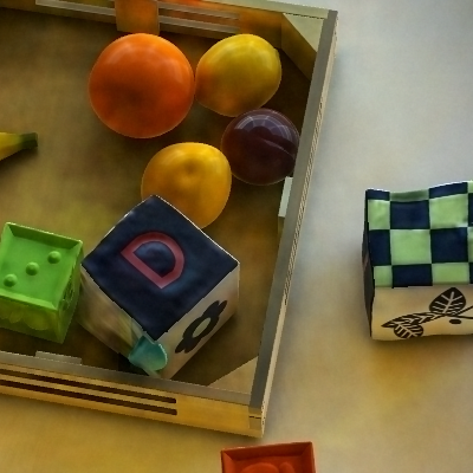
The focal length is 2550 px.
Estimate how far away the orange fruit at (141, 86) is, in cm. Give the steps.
True span ≈ 7.2 cm
Opposite edges: (118, 133), (165, 39)
Span in the image = sqrt((165 - 118)^2 + (133 - 39)^2) = 105 px
Distance from the camera = focal length * true span / span in the image = 2550 * 7.2 / 105 = 174.9 cm
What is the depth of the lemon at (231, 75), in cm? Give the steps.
True span ≈ 5.9 cm
Opposite edges: (195, 75), (281, 75)
Span in the image = 281 - 195 = 86 px
Distance from the camera = focal length * true span / span in the image = 2550 * 5.9 / 86 = 174.9 cm
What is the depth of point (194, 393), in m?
1.639
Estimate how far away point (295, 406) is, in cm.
168.9
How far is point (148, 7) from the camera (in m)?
1.775
